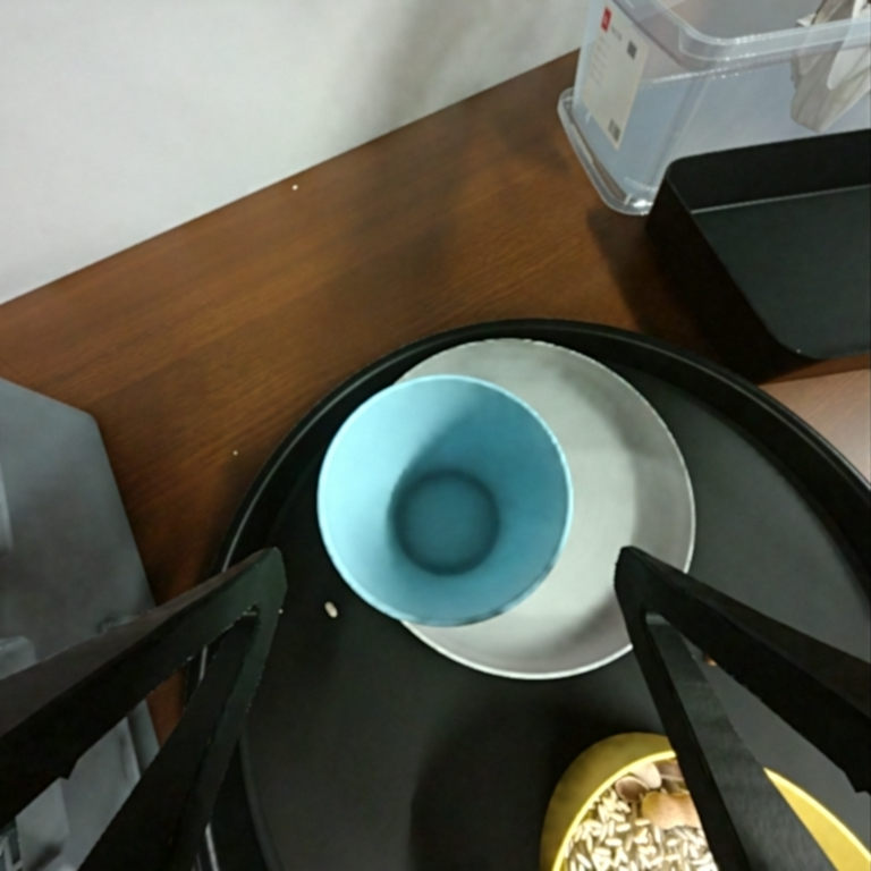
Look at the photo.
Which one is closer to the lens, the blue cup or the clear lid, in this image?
the blue cup
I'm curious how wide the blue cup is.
~7.6cm
